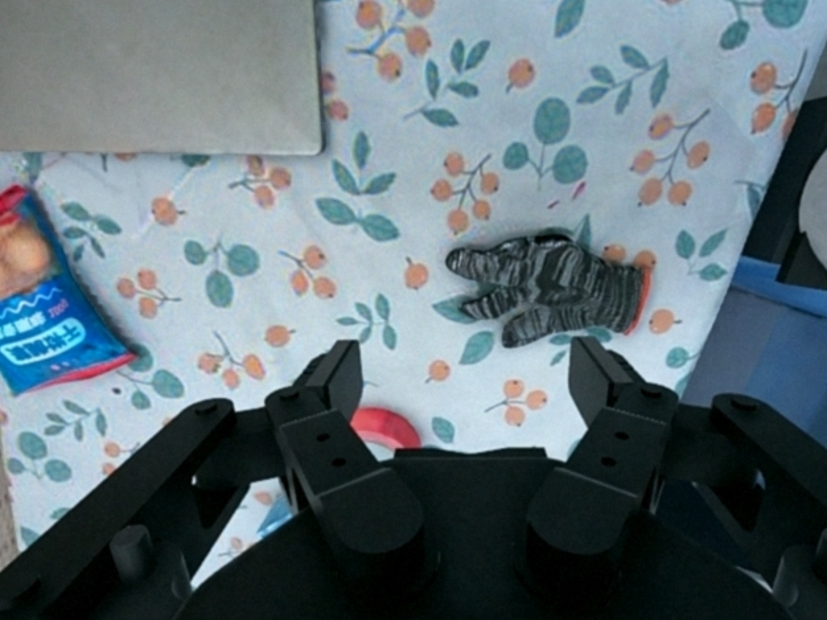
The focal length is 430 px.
Wrist camera view: which way, up or down, to aim the gripper at the surface at (334, 228)?
A. up
B. down
A
Q: how far are the fingertips from the surface at (197, 25)?
A. 8.4 inches
B. 14.4 inches
C. 24.7 inches
B
Sideways distance, fingertips to the surface at (163, 8)?
A. right: 9.2 inches
B. left: 9.2 inches
B
